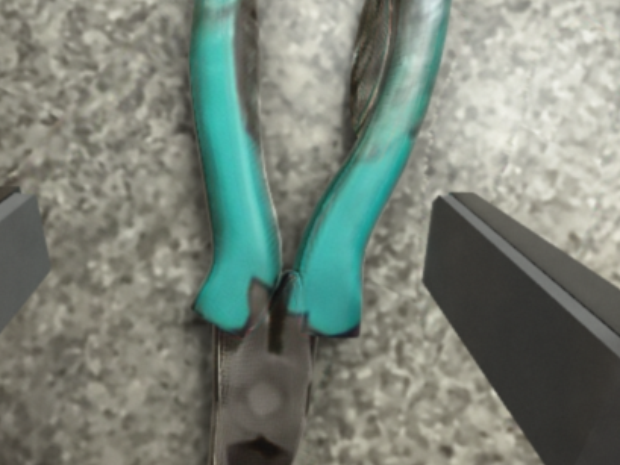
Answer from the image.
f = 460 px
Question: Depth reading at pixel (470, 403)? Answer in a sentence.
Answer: Relative to the camera, pixel (470, 403) sits at a depth of 12.6 cm.

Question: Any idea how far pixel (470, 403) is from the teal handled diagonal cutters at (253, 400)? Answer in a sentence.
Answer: The segment joining pixel (470, 403) and the teal handled diagonal cutters at (253, 400) has a length of 5.9 cm.

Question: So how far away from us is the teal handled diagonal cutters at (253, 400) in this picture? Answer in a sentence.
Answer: In this image, the depth of the teal handled diagonal cutters at (253, 400) is roughly 10.8 cm.

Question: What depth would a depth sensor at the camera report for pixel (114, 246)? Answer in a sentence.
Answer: In this image, the depth of pixel (114, 246) is roughly 11.7 cm.

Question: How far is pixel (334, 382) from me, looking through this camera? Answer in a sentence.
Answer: By my estimate, pixel (334, 382) is 12.2 cm from the camera.

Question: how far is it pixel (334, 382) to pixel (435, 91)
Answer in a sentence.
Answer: The direct distance between pixel (334, 382) and pixel (435, 91) works out to 8.2 cm.

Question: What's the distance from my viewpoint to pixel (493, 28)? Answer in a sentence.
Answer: Seen from the camera, pixel (493, 28) lies at a depth of 13.0 cm.

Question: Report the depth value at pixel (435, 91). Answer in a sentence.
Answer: The camera sees pixel (435, 91) at a depth of 12.8 cm.

